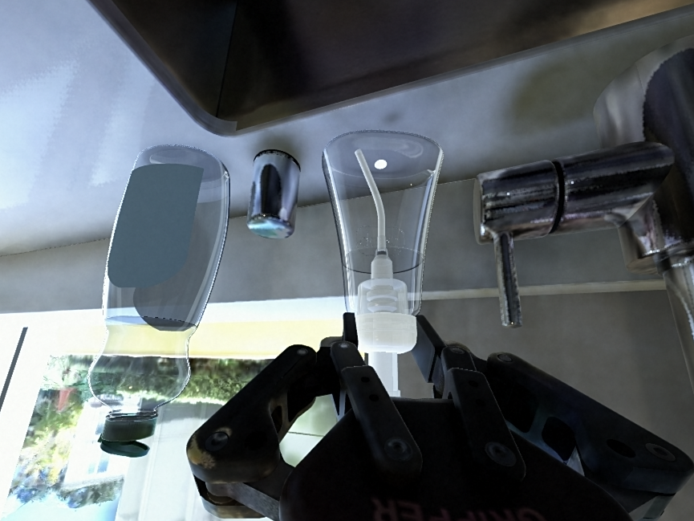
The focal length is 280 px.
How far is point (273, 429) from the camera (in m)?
0.08
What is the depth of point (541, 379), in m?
0.10
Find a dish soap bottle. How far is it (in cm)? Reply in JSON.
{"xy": [160, 286], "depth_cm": 18.8}
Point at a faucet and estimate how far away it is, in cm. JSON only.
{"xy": [659, 148], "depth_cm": 13.6}
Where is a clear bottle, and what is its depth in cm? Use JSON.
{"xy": [380, 178], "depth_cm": 16.1}
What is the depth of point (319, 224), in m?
0.28
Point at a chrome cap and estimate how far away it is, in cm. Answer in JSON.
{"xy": [267, 202], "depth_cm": 21.0}
